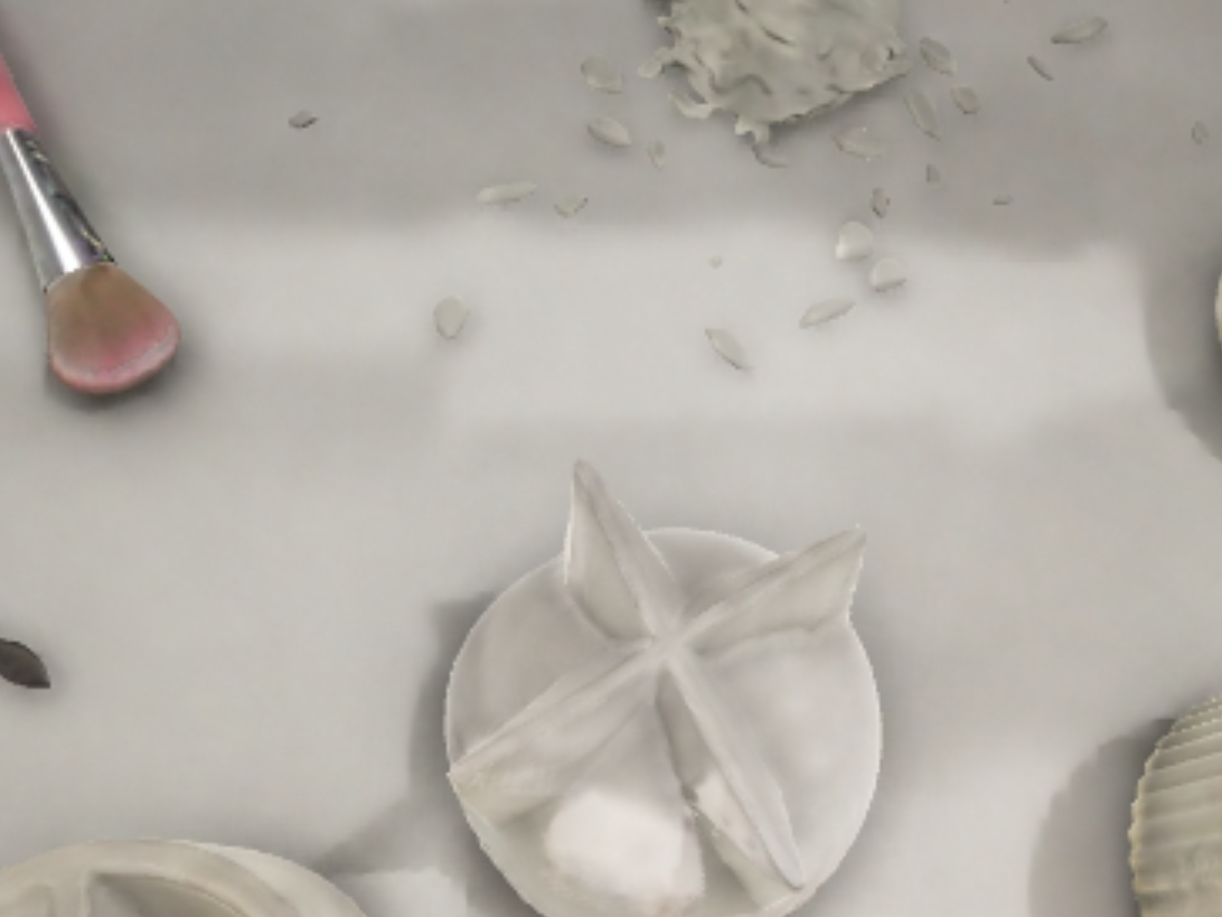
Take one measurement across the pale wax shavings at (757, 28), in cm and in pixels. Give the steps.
Actual size ≈ 6.2 cm
Opposite edges: (675, 40), (899, 10)
Size in the image = sqrt((899 - 675)^2 + (40 - 10)^2) = 226 px
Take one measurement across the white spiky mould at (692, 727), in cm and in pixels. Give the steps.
Actual size ≈ 8.0 cm
Opposite edges: (453, 670), (879, 772)
Size in the image = sqrt((879 - 453)^2 + (772 - 670)^2) = 438 px
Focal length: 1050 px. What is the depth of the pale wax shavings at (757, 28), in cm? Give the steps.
Distance from the camera = focal length * actual size / size in the image = 1050 * 6.2 / 226 = 28.8 cm
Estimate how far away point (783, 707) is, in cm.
17.3
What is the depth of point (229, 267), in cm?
25.1
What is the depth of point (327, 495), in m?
0.23
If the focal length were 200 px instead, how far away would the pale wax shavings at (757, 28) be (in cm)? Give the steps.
Distance from the camera = focal length * actual size / size in the image = 200 * 6.2 / 226 = 5.5 cm
